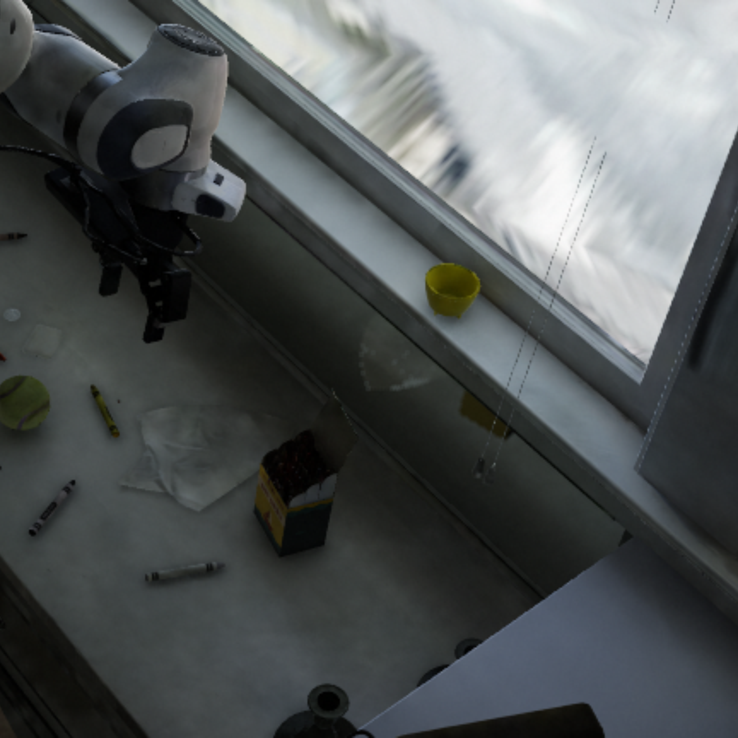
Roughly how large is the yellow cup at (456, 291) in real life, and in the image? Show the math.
Actual size ≈ 5.8 cm
Opposite edges: (425, 291), (480, 291)
Size in the image = 480 − 425 = 55 px
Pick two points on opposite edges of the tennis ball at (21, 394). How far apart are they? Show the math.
Actual size ≈ 6.3 cm
Opposite edges: (21, 375), (21, 430)
Size in the image = 430 − 375 = 55 px
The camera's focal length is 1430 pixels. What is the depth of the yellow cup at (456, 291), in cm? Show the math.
Depth = focal length × actual size ÷ size in the image = 1430 × 5.8 ÷ 55 = 150.8 cm
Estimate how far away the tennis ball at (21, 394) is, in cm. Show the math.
Depth = focal length × actual size ÷ size in the image = 1430 × 6.3 ÷ 55 = 163.8 cm
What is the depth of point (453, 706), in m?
1.280
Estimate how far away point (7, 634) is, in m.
1.706
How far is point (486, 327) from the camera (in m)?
1.552
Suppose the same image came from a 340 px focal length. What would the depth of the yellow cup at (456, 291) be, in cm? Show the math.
Depth = focal length × actual size ÷ size in the image = 340 × 5.8 ÷ 55 = 35.9 cm
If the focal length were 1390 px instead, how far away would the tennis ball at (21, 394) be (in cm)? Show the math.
Depth = focal length × actual size ÷ size in the image = 1390 × 6.3 ÷ 55 = 159.2 cm
